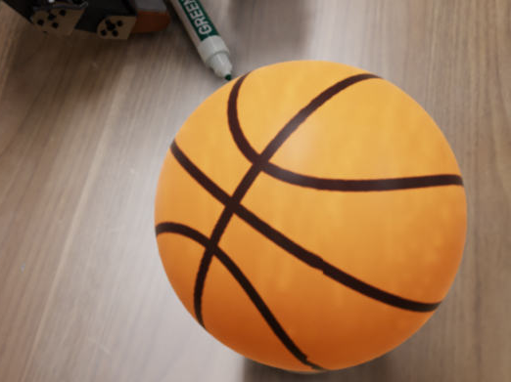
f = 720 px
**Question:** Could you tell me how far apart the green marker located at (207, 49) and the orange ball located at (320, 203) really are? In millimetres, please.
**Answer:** 274 mm

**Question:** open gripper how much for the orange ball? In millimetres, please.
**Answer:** 106 mm

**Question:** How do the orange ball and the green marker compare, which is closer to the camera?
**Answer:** the orange ball

